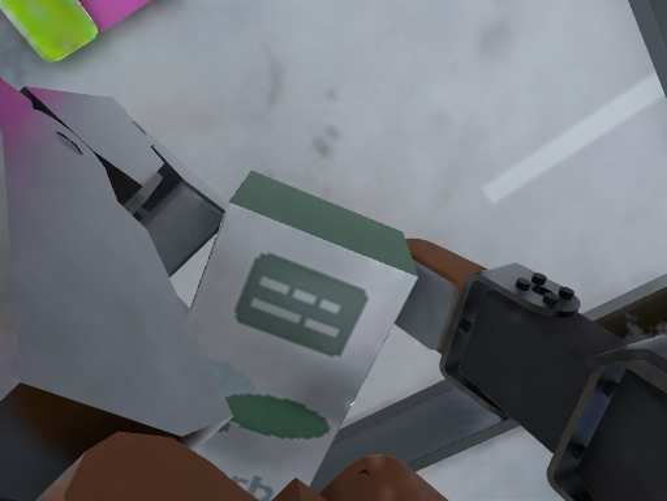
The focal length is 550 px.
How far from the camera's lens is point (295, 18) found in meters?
0.225

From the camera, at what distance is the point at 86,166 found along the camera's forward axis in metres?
0.083

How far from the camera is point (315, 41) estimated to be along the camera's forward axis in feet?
0.750

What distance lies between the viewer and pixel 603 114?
0.237 m

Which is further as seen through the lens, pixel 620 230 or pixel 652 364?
pixel 620 230

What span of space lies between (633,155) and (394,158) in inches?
4.21

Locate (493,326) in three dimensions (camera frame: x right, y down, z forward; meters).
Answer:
(0.044, 0.021, 0.151)

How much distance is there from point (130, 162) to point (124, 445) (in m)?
0.079

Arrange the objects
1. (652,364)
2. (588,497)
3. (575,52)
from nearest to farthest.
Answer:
(652,364)
(588,497)
(575,52)

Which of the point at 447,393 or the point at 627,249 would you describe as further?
the point at 447,393

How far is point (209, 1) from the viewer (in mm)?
224

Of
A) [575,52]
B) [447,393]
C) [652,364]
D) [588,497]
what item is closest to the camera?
[652,364]

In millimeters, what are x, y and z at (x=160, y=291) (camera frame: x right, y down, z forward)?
(-22, 5, 69)

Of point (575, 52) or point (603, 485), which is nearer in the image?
point (603, 485)

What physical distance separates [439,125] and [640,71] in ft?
0.281

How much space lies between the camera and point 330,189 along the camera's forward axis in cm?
25.4

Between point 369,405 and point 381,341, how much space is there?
0.154m

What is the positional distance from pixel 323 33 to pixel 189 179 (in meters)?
0.106

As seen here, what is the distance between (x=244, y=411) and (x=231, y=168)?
0.121 metres

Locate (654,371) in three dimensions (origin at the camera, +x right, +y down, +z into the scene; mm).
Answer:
(68, 26, 115)

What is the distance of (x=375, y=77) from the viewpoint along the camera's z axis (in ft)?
0.767

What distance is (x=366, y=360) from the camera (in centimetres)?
16.2

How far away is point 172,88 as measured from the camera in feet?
0.779
